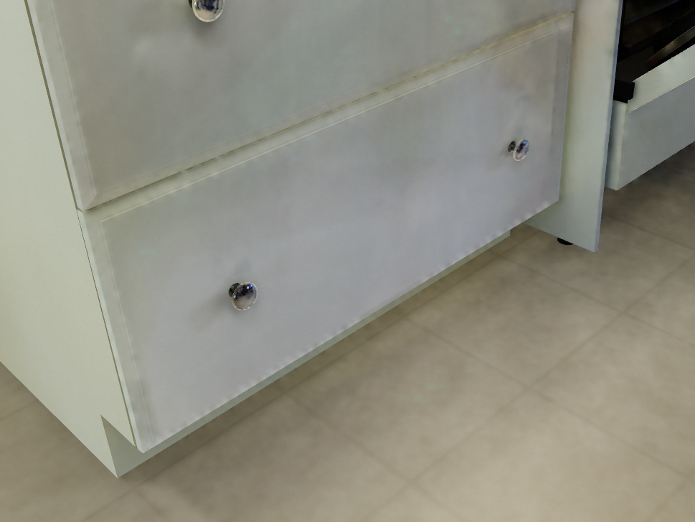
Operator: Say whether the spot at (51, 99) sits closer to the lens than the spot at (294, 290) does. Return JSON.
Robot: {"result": true}
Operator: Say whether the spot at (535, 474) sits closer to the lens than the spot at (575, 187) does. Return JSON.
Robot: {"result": true}
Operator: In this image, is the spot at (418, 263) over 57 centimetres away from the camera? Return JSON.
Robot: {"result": true}
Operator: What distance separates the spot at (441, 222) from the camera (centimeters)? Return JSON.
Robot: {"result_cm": 115.0}
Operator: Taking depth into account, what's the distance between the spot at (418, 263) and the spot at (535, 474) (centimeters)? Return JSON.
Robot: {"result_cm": 30.8}
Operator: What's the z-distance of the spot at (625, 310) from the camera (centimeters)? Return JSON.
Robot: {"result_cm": 127.7}
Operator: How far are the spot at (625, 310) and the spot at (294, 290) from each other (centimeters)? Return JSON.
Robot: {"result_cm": 54.9}
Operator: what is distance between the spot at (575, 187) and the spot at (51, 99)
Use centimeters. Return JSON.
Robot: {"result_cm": 84.8}
